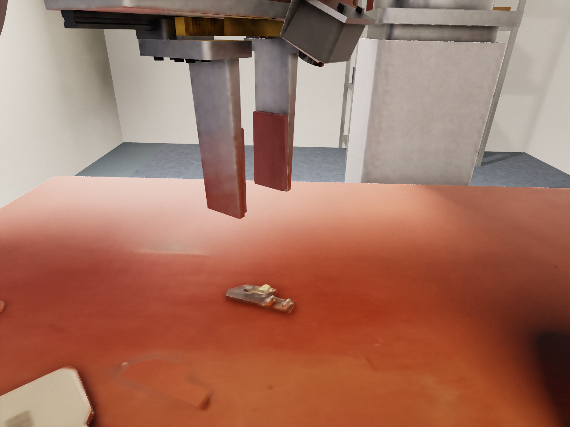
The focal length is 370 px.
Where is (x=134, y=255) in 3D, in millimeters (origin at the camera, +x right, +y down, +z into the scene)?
(-107, 30, 260)

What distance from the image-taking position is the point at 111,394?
0.529ft

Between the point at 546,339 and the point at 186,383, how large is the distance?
0.189 m

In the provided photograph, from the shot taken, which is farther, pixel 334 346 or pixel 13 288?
pixel 13 288

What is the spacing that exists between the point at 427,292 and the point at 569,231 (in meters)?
0.172

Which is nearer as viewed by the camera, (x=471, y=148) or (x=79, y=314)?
(x=79, y=314)

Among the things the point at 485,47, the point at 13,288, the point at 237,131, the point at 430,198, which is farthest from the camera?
the point at 485,47

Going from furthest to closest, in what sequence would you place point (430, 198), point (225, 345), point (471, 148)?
point (471, 148)
point (430, 198)
point (225, 345)

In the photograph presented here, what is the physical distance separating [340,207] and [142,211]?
0.178 metres

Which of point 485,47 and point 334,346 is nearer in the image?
point 334,346

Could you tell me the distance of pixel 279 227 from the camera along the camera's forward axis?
0.303 m

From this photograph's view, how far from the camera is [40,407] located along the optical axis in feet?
0.497

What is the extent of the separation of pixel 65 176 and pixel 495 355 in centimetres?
41.4

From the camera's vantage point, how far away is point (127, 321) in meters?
0.201

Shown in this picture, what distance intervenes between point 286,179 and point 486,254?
0.562ft

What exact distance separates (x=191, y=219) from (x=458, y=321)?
21.3cm

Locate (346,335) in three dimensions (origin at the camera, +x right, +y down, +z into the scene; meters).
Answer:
(0.033, 0.066, 0.196)

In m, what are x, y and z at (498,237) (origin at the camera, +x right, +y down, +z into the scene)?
(0.173, 0.020, 0.296)

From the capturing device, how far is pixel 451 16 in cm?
37.6

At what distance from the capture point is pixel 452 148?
0.443m

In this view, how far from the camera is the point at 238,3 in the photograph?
12.7cm

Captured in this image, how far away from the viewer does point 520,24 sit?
381 mm

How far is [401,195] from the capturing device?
0.369m
